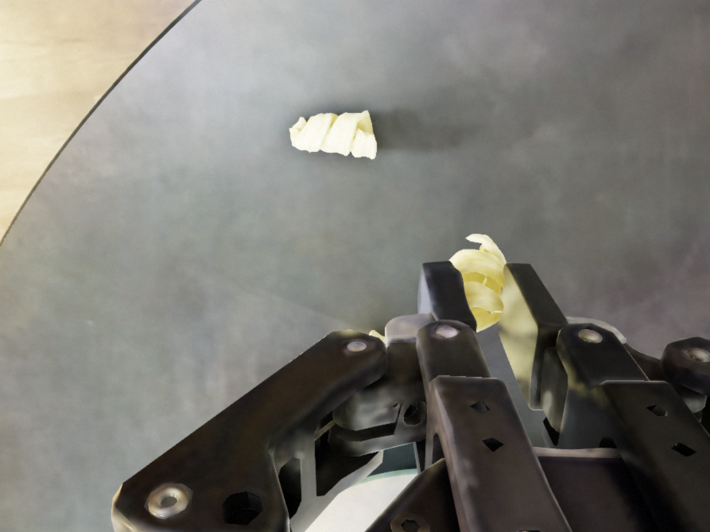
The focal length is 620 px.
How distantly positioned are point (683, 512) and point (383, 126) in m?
0.195

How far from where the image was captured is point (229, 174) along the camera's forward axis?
0.258 m

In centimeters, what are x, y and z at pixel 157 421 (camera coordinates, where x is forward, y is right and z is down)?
(30.8, -9.9, 7.8)

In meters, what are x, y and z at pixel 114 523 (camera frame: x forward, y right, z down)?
(0.081, -0.032, 0.034)

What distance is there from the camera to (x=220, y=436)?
3.71 inches

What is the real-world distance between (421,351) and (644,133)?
0.180 meters

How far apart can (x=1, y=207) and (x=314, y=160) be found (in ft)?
3.335

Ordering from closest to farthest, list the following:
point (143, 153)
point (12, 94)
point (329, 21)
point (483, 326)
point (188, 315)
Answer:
point (483, 326) → point (329, 21) → point (143, 153) → point (188, 315) → point (12, 94)

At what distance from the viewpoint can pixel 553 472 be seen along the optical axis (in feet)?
0.301

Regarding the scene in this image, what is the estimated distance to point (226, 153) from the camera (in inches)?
10.02

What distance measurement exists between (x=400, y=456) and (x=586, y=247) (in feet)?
0.452

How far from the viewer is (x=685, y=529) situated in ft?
0.247

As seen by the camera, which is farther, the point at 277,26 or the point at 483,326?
the point at 277,26

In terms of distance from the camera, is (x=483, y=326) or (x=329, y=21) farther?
(x=329, y=21)

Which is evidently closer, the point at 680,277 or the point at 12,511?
the point at 680,277

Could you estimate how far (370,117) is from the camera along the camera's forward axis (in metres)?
0.247

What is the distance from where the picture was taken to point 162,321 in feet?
0.939

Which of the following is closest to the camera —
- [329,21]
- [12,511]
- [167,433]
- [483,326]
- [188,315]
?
[483,326]

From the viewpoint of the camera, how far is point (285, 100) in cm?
24.6

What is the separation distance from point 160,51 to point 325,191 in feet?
0.277

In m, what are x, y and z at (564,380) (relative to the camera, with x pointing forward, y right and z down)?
(0.123, 0.042, 0.023)

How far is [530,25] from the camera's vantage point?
0.763ft

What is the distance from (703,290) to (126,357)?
0.266 meters
